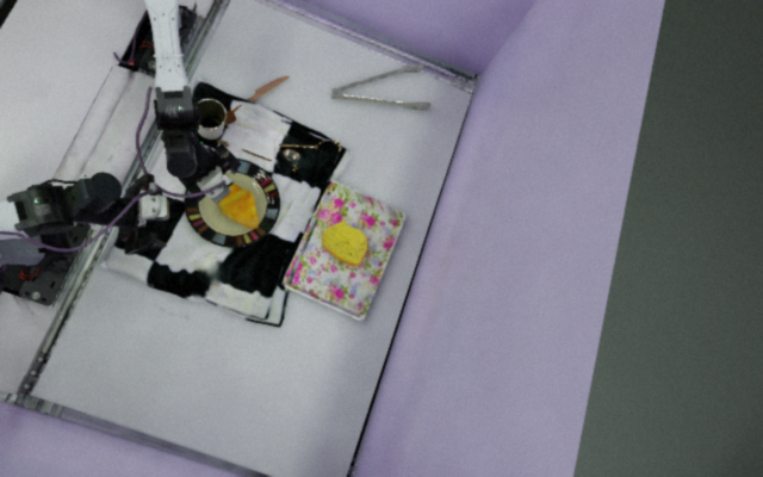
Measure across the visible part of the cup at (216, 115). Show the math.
Physical span ≈ 8.9 cm
Edge pixels: (216, 101), (216, 138)
Span in pixels = 138 - 101 = 37 px
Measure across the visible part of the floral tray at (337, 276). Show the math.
Physical span ≈ 30.3 cm
Edge pixels: (321, 303), (369, 196)
Span in pixels = sqrt((369 - 321)^2 + (303 - 196)^2) = 117 px
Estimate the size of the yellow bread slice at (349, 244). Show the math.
Physical span ≈ 11.4 cm
Edge pixels: (325, 229), (364, 254)
Span in pixels = sqrt((364 - 325)^2 + (254 - 229)^2) = 46 px
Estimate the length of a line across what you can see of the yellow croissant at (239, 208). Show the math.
Physical span ≈ 8.1 cm
Edge pixels: (234, 221), (249, 190)
Span in pixels = sqrt((249 - 234)^2 + (221 - 190)^2) = 34 px
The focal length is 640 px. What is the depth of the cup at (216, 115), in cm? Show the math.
Depth = focal length * physical span / span in pixels = 640 * 8.9 / 37 = 153.9 cm
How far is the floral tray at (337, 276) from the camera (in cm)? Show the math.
Depth = focal length * physical span / span in pixels = 640 * 30.3 / 117 = 165.7 cm
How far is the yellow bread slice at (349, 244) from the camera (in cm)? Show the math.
Depth = focal length * physical span / span in pixels = 640 * 11.4 / 46 = 158.6 cm
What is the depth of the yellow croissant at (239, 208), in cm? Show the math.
Depth = focal length * physical span / span in pixels = 640 * 8.1 / 34 = 152.5 cm
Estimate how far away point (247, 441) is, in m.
1.44
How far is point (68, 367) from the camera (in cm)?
139.6
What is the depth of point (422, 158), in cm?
172.0
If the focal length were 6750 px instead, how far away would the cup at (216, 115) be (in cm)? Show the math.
Depth = focal length * physical span / span in pixels = 6750 * 8.9 / 37 = 1623.6 cm
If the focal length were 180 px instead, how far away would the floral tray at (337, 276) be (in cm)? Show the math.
Depth = focal length * physical span / span in pixels = 180 * 30.3 / 117 = 46.6 cm
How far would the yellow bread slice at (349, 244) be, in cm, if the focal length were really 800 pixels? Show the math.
Depth = focal length * physical span / span in pixels = 800 * 11.4 / 46 = 198.3 cm
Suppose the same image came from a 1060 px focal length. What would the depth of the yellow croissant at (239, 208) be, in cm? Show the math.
Depth = focal length * physical span / span in pixels = 1060 * 8.1 / 34 = 252.5 cm
